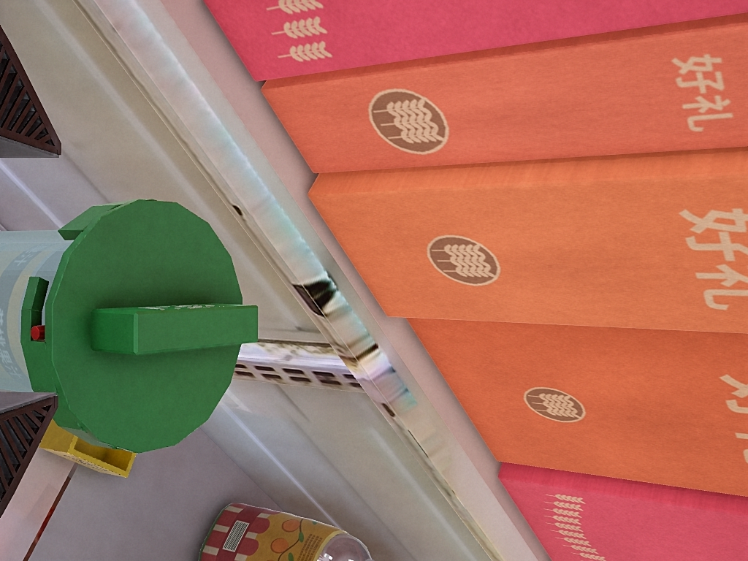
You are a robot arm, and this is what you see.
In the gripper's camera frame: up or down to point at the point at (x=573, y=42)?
Up
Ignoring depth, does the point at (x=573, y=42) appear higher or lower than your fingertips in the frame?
Higher
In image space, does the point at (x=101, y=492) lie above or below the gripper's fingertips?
Below
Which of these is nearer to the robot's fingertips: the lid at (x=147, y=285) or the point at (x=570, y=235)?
The lid
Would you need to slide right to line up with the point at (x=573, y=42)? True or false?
True
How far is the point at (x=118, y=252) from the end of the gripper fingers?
Approx. 115 mm
